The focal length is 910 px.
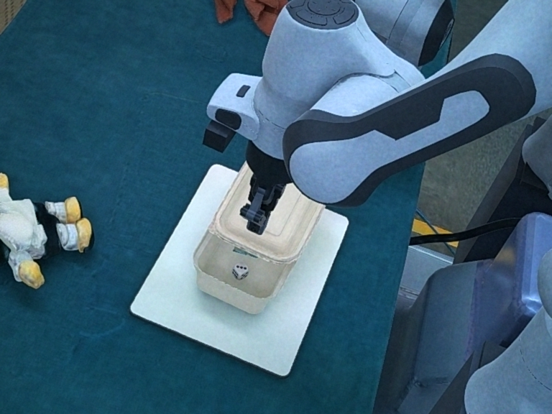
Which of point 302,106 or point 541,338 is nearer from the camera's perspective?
point 302,106

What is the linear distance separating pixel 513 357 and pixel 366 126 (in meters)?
0.438

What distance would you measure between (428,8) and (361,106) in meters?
0.500

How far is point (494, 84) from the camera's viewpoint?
0.716 metres

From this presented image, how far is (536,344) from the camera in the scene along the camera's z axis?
1.032 meters

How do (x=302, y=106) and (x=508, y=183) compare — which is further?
(x=508, y=183)

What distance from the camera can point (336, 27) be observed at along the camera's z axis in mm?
856

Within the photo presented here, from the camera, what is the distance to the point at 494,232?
157.3 centimetres

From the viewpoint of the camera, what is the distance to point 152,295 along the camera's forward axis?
1.172 meters

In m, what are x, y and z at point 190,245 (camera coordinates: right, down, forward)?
(-0.116, 0.052, 1.237)

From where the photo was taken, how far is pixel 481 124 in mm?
739

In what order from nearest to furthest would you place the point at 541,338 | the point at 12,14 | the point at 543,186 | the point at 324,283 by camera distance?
the point at 541,338
the point at 324,283
the point at 543,186
the point at 12,14

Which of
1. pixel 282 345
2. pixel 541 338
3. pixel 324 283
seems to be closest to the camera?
pixel 541 338

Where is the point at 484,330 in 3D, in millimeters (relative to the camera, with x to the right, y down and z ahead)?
(319, 189, 1391)

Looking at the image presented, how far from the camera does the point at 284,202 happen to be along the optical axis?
1.204 metres

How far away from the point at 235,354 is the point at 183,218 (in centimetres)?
22.3

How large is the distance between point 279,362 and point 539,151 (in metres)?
0.598

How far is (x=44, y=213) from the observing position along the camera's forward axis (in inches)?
46.26

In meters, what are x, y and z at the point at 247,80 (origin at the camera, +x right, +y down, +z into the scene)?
(-0.031, -0.141, 1.005)

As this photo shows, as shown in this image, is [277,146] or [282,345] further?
[282,345]

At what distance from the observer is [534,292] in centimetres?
128.2

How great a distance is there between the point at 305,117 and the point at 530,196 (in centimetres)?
76.7

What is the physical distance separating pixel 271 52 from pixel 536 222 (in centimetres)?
64.3
